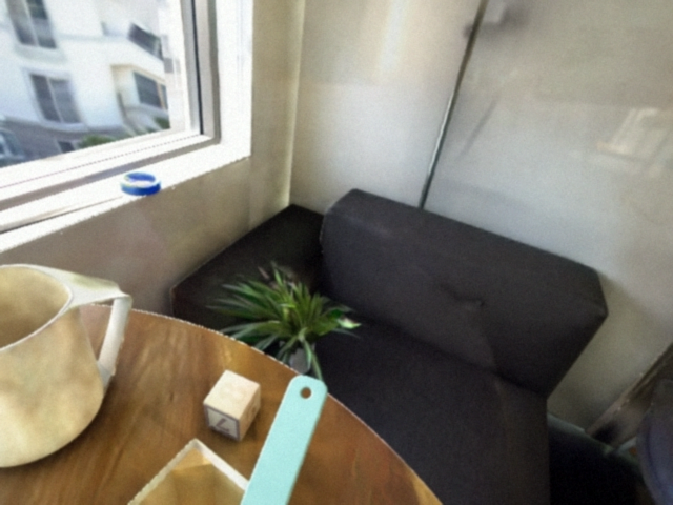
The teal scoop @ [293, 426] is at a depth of 19.4 centimeters.
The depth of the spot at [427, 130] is 124.7 centimeters.
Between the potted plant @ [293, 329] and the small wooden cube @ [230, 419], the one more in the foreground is the small wooden cube.
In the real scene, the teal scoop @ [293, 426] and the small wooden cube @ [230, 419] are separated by 7.6 centimeters, point to point.
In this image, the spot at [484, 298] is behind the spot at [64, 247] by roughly 34.2 centimeters.
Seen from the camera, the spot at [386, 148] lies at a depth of 134.0 centimeters.
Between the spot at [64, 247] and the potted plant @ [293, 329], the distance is 56.8 centimeters.
